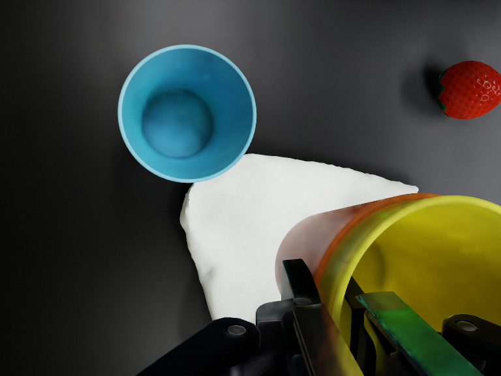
<question>How deep is the red strawberry relative to the fingertips, in the gripper's pointing direction? Measure in centimetres.</question>
<answer>About 21.0 cm</answer>
<question>How far away from the fingertips is the blue cup at (x=196, y=126)? Measure in centimetres.</question>
<answer>About 21.4 cm</answer>
<question>Is pixel (x=211, y=207) less than 7.9 cm from the gripper's fingertips? (Y/N)</question>
<answer>N</answer>
<question>After going 10 cm forward, am I still short of pixel (x=96, y=145)? (Y/N)</question>
<answer>Y</answer>
<question>How far above or below the gripper's pointing line does the red strawberry sit in the in-hand camera? Measure in centimetres.</question>
<answer>Up 6.1 cm</answer>
<question>how far sideways is pixel (x=96, y=145) from the tool tip
Measure in centimetres.</question>
<answer>Left 12.0 cm</answer>
<question>Would you say pixel (x=465, y=194) is less than 54 cm from the gripper's fingertips? (Y/N)</question>
<answer>Y</answer>
<question>What side-to-side motion aligns the claw with the red strawberry? Measure in centimetres.</question>
<answer>Right 15.2 cm</answer>
